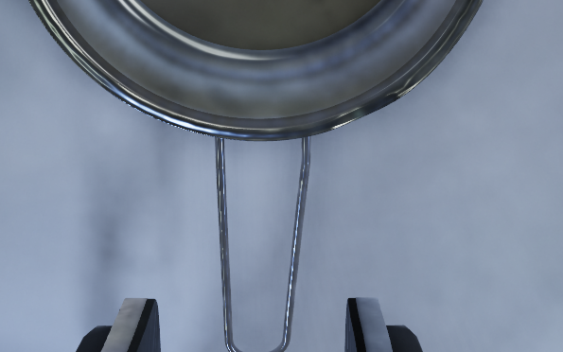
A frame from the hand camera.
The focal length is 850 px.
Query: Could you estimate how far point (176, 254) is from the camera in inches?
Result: 9.5
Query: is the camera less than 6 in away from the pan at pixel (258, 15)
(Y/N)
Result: N
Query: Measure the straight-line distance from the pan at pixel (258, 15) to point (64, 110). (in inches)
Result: 2.2
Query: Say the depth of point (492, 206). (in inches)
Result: 9.1
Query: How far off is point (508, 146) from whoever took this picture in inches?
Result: 8.7
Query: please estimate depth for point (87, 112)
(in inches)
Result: 8.6
